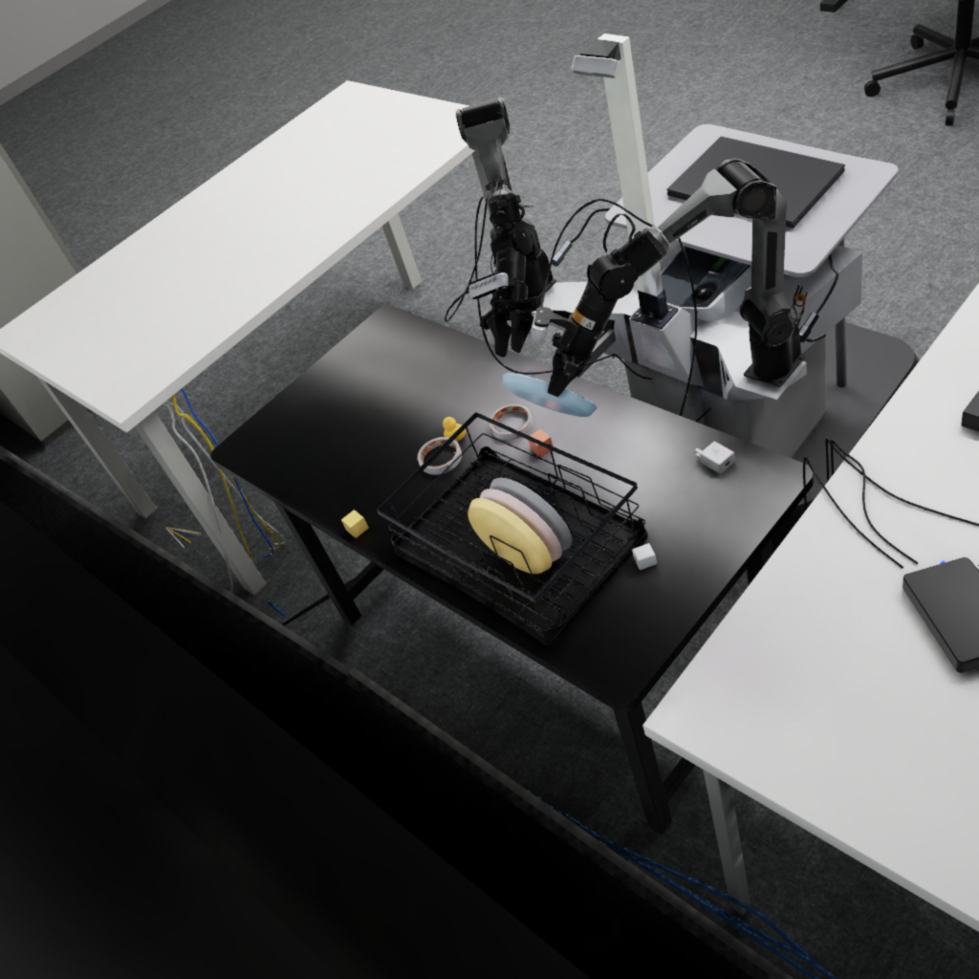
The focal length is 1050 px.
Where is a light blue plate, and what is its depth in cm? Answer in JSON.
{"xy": [536, 395], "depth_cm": 188.8}
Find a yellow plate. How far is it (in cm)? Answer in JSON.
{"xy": [488, 513], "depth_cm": 182.1}
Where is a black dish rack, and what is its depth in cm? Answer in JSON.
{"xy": [573, 576], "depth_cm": 190.0}
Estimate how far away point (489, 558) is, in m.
1.978
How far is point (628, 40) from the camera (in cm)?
176.8
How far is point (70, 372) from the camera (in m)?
2.626
